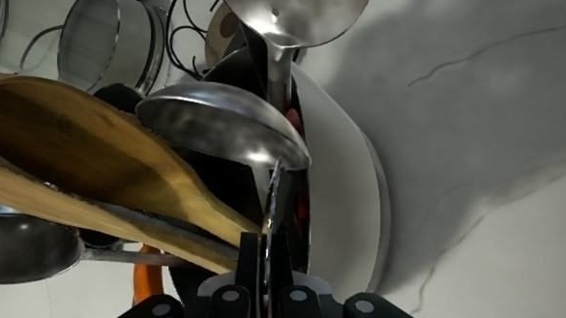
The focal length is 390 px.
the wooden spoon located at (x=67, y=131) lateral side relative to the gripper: Left.
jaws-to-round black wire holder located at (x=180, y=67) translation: Left by 84 millimetres, up by 44 millimetres, forward by 269 millimetres.
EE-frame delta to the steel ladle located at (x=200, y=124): Left by 28 millimetres, up by 46 millimetres, forward by 31 millimetres.
